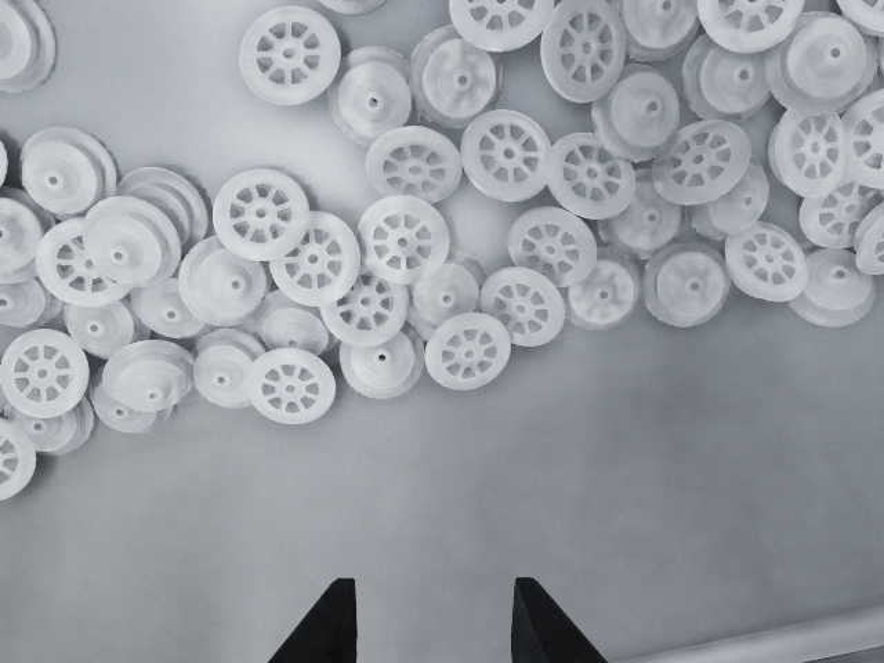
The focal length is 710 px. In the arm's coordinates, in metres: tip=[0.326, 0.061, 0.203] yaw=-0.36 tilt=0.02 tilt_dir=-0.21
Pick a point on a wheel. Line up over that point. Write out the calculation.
Wheel: pixel (808, 61)
Where the gripper would land: (425, 316)
Gap right in the image ≈ 0.102 m
Gap up in the image ≈ 0.080 m
Image right, in the arm's axes = (cos(yaw), sin(yaw)) = (cos(-0.36), sin(-0.36)) = (0.936, -0.352)
Image up, in the arm's axes = (-sin(yaw), cos(yaw)) = (0.352, 0.936)
Move = gap right * image right + gap up * image up = 0.102 * (0.936, -0.352) + 0.080 * (0.352, 0.936) = (0.124, 0.039) m
New position = tip + move = (0.326, 0.061) + (0.124, 0.039) = (0.450, 0.100) m
Length of the move = sqrt(0.124^2 + 0.039^2) = 0.130 m
Lined up already (within 0.02 m)? 0.130 >= 0.02, so no
